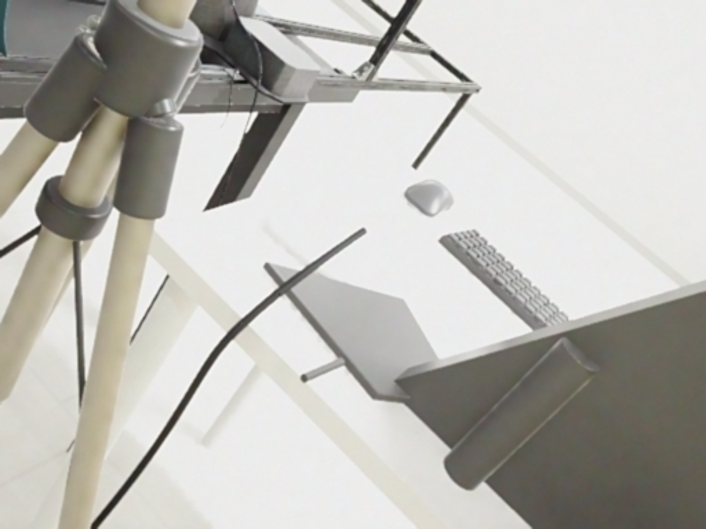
Input: I need to know: is pixel [71, 179] nearer the camera than the mouse at pixel [430, 204] is?
Output: yes
Input: How far does pixel [77, 244] lie from the point of view of this shot?
Output: 52.2 centimeters or so.
Input: nearer the camera? the keyboard at pixel [499, 281] or pixel [95, 391]
Output: The nearer one is pixel [95, 391].
Input: Looking at this photo, what's the depth of pixel [156, 179]?
Output: Roughly 46.5 centimeters.
Input: closer to camera: pixel [386, 80] or pixel [275, 30]?
Output: Looks like pixel [275, 30].
Input: I want to know how far pixel [142, 2] is from the camera.
Output: Looks like 42.8 centimeters.
